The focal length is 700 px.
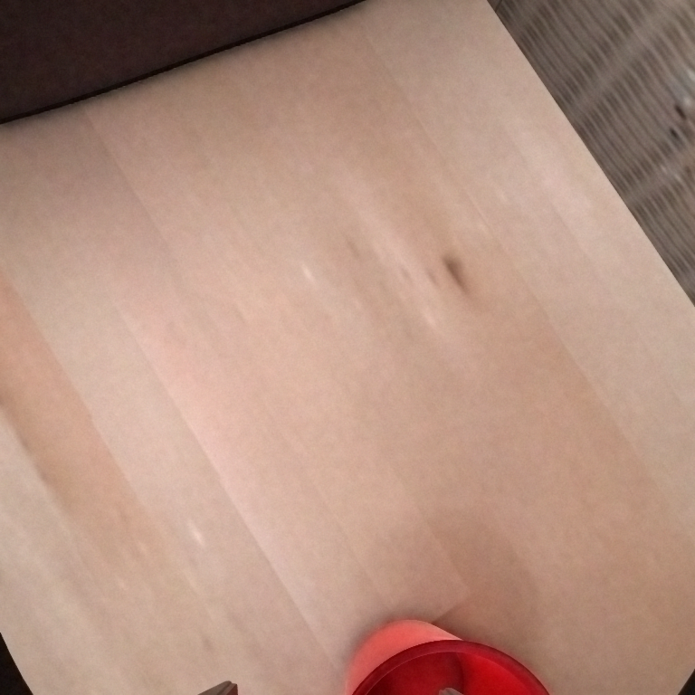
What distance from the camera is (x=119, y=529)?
11.66 inches

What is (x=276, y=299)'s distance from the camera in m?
0.315

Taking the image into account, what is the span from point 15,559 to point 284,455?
0.118 m

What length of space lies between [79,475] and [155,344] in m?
0.064

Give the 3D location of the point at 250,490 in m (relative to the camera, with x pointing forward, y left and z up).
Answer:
(0.303, 0.042, -0.062)

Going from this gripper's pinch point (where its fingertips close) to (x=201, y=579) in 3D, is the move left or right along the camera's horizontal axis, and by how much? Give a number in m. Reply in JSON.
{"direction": "left", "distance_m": 0.060}

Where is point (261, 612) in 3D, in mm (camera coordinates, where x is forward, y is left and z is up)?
(297, 37, -112)

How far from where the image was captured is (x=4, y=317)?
30.3cm

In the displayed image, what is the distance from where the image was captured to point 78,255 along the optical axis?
310mm

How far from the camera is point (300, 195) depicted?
32.2 cm

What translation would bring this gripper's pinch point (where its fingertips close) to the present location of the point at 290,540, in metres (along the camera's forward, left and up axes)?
(0.155, 0.023, -0.009)

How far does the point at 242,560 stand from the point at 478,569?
10.3 centimetres

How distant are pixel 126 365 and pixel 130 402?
1.6cm

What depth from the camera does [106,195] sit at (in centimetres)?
31.4

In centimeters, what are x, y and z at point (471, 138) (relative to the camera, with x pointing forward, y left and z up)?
(33.3, -5.9, 9.9)

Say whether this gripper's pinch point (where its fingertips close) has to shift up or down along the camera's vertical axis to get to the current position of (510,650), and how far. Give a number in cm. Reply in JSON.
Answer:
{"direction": "down", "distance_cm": 5.7}

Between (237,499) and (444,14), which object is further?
(444,14)

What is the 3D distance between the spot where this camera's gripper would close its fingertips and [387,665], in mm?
78

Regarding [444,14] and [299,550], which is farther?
[444,14]

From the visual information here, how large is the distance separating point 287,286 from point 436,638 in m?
0.159

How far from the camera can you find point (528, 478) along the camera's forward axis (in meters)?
0.314

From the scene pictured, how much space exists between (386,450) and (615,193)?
0.542ft

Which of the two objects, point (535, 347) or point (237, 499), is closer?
point (237, 499)

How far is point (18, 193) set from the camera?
1.020 feet

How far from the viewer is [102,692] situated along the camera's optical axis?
0.942 ft
